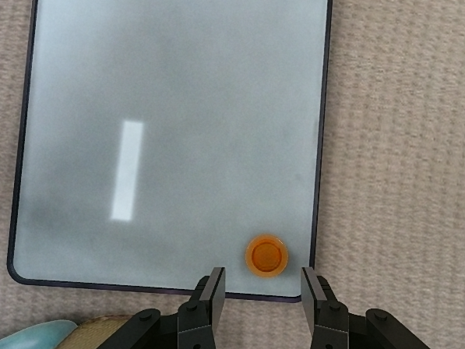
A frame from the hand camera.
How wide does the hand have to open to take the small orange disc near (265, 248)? 0.030 m.
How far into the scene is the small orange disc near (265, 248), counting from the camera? 0.167 m.
